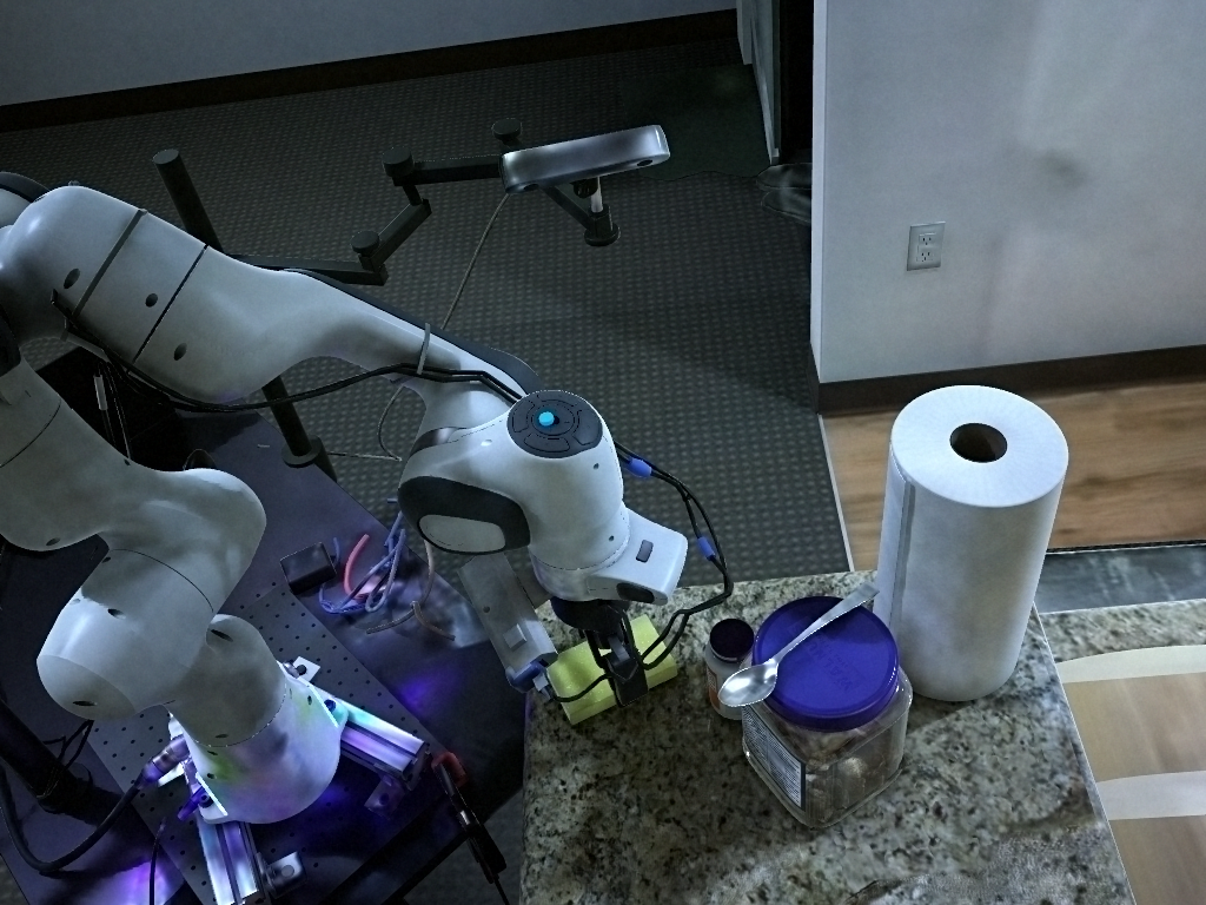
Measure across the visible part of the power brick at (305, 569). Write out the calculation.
Physical size: about 6.3 cm
Edge pixels: (285, 578), (330, 559)
Size in the image = sqrt((330 - 285)^2 + (578 - 559)^2) = 49 px
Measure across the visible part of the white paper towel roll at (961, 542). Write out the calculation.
Physical size: about 13.0 cm
Edge pixels: (882, 523), (1043, 562)
Size in the image = sqrt((1043 - 882)^2 + (562 - 523)^2) = 166 px
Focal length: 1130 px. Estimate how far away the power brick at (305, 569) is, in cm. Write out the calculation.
Depth = focal length * physical size / size in the image = 1130 * 6.3 / 49 = 145.3 cm
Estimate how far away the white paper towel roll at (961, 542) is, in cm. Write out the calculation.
Depth = focal length * physical size / size in the image = 1130 * 13.0 / 166 = 88.5 cm
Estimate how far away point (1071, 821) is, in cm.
95.4
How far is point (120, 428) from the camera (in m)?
1.716
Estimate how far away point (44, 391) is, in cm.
90.7
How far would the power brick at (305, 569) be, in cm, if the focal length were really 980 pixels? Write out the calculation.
Depth = focal length * physical size / size in the image = 980 * 6.3 / 49 = 126.0 cm
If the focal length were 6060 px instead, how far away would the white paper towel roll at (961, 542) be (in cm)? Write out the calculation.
Depth = focal length * physical size / size in the image = 6060 * 13.0 / 166 = 474.6 cm
